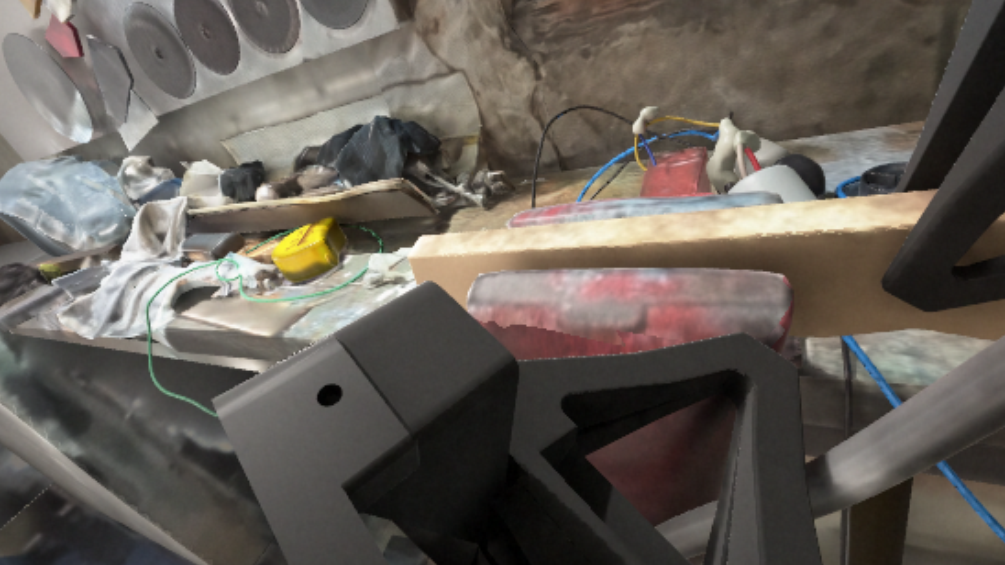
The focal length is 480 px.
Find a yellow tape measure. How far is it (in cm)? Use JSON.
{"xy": [303, 263], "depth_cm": 49.9}
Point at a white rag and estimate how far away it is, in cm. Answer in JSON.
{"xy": [143, 255], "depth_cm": 64.1}
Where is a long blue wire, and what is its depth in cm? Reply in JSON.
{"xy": [985, 516], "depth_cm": 19.7}
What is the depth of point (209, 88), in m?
0.70
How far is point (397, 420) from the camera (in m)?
0.04
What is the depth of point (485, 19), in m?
0.52
